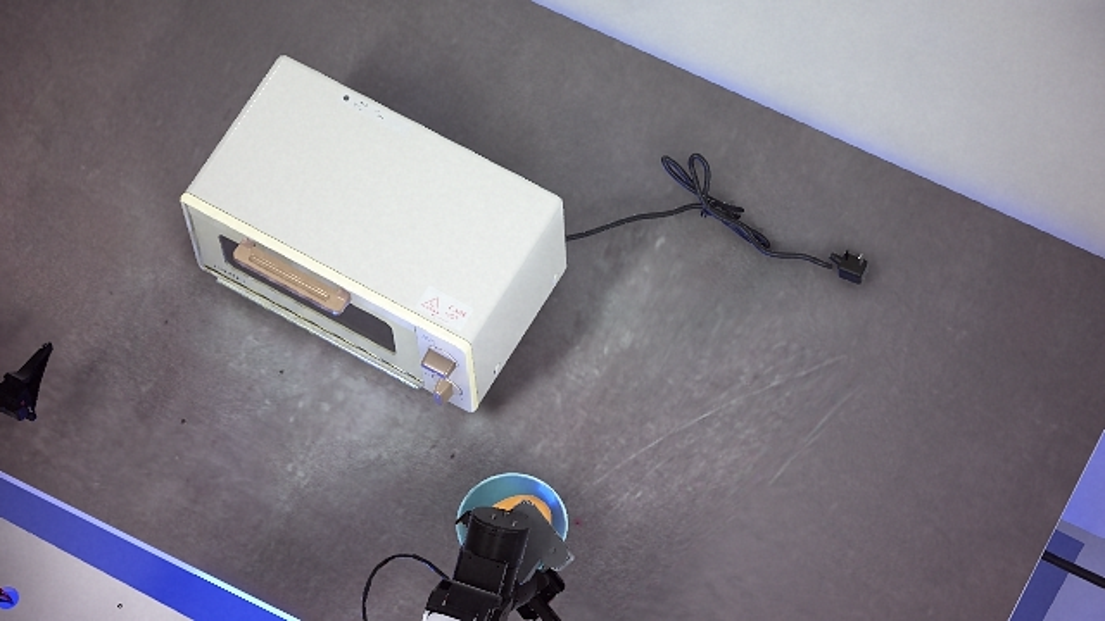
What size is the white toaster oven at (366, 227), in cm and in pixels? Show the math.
Physical span ≈ 39.1 cm
Edges: (217, 145), (533, 319)
Span in the image = √((533 - 217)² + (319 - 145)²) = 361 px
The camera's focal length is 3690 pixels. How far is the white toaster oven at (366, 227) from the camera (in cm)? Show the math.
Distance from the camera = focal length × physical span / span in the image = 3690 × 39.1 / 361 = 399.7 cm
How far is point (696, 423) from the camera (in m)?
4.047
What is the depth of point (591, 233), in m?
4.091
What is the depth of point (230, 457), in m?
4.037
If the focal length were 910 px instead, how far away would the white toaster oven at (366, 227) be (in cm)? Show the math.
Distance from the camera = focal length × physical span / span in the image = 910 × 39.1 / 361 = 98.6 cm
